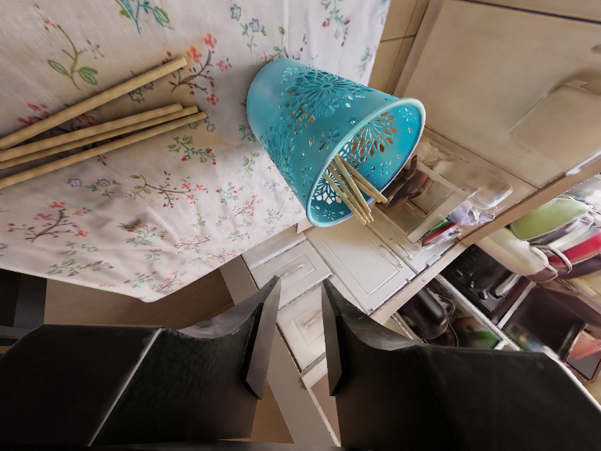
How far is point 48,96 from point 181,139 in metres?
0.086

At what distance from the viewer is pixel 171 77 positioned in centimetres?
16.2

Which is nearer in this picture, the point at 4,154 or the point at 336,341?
the point at 336,341

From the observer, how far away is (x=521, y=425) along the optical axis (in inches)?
0.81

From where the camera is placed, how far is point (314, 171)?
0.132 meters

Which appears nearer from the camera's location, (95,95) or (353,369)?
(353,369)

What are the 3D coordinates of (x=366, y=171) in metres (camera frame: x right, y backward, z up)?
(0.083, -0.227, 0.068)

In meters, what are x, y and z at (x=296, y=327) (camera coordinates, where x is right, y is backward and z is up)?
(-0.017, -0.718, -0.405)

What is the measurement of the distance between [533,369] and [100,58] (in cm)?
25.4

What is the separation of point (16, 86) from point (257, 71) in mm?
178

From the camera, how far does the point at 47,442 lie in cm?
1.9

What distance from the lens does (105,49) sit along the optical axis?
0.132 meters

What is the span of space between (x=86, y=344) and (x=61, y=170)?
24.0 cm

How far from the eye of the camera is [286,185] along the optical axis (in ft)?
1.151

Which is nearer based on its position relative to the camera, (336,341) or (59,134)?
(336,341)

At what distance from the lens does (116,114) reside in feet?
0.521

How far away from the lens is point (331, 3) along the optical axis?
18.5 centimetres
